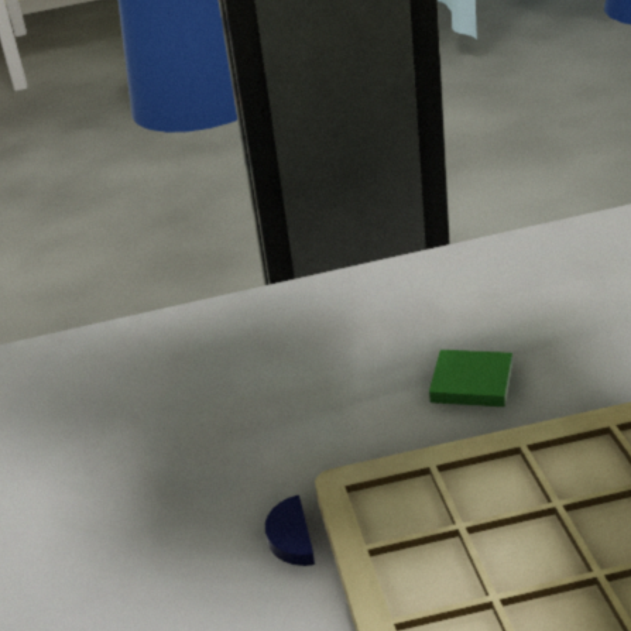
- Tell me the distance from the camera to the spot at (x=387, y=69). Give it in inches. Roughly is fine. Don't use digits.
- Thirty-one inches
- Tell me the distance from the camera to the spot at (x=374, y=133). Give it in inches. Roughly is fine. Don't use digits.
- Thirty-two inches
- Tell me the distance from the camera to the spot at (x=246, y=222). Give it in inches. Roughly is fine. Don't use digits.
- Eighty-four inches
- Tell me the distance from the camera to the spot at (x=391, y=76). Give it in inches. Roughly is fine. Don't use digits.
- Thirty-one inches
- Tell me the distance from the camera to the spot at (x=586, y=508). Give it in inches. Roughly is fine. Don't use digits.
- Thirteen inches
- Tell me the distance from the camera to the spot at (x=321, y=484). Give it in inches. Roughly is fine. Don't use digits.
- Fourteen inches
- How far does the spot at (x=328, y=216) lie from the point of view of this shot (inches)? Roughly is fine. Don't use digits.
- Thirty-three inches
